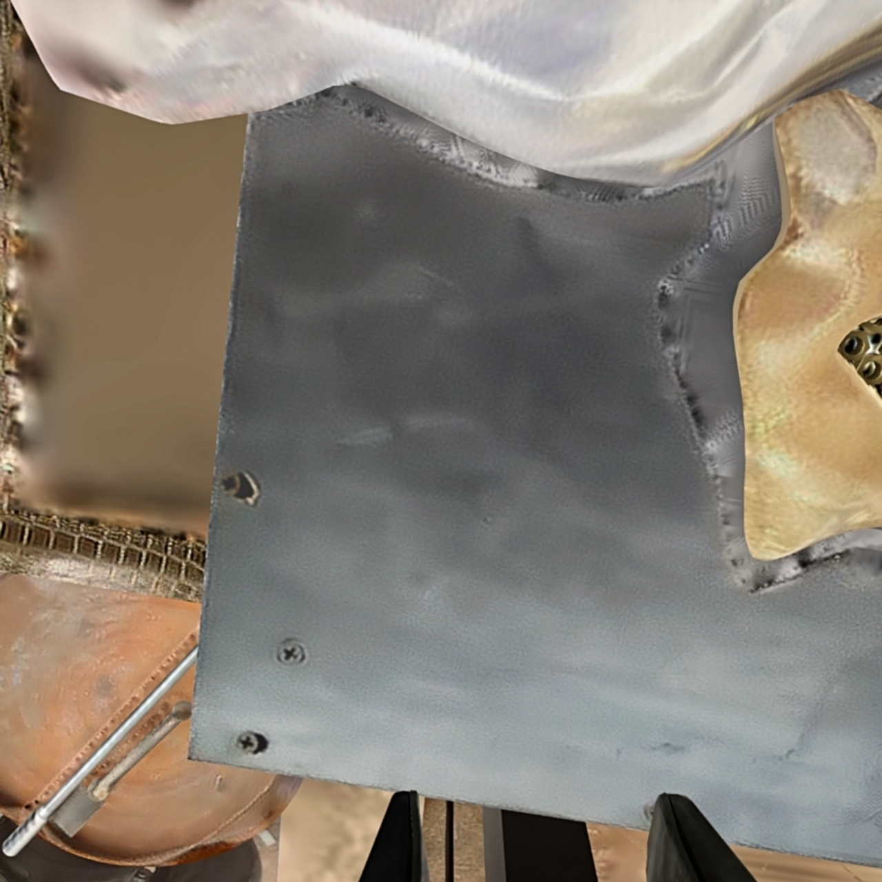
What 3D move, in the hand's own frame, puts the fingertips on point (x=747, y=303)? Give it in centimetres. Round it.

6 cm right, 4 cm up and 11 cm forward, relative to the hand.

To grab point (x=249, y=4), do I steer left or right?

Left!

Please give the three-axis offset from the jaws to point (x=367, y=86). Give it in centimetres. Round it.

Go 3 cm left, 8 cm up and 13 cm forward.

